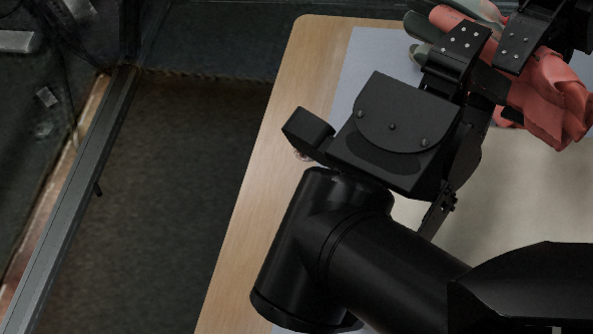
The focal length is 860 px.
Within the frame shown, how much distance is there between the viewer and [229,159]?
198.3 cm

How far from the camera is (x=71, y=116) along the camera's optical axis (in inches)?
83.17

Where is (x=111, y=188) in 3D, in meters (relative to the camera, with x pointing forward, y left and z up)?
(1.985, 0.427, -0.049)

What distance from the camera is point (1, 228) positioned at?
1.964 meters

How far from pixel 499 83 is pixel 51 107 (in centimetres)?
156.8

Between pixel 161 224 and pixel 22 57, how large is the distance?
70.5cm

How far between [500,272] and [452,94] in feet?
0.909

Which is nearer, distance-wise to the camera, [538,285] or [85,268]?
[538,285]

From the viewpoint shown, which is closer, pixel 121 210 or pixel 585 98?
pixel 585 98

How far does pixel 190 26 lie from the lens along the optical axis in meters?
2.257

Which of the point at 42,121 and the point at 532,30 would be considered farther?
the point at 42,121

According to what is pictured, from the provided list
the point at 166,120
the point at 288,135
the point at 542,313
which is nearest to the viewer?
the point at 542,313

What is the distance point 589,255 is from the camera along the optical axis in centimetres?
49.9

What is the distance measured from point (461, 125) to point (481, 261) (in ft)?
0.603

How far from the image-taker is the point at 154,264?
6.066 ft

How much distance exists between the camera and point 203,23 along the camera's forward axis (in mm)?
2256

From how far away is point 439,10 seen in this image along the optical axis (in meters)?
0.801

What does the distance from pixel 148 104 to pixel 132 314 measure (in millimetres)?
568

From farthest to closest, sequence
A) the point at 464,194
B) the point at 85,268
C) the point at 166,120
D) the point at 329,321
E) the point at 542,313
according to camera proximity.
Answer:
the point at 166,120 → the point at 85,268 → the point at 464,194 → the point at 329,321 → the point at 542,313

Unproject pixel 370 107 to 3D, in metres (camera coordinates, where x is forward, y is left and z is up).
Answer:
(0.735, -0.063, 0.050)

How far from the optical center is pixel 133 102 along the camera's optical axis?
6.987ft

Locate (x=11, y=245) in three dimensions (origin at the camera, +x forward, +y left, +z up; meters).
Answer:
(1.932, 0.642, -0.176)

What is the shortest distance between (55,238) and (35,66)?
58.2cm
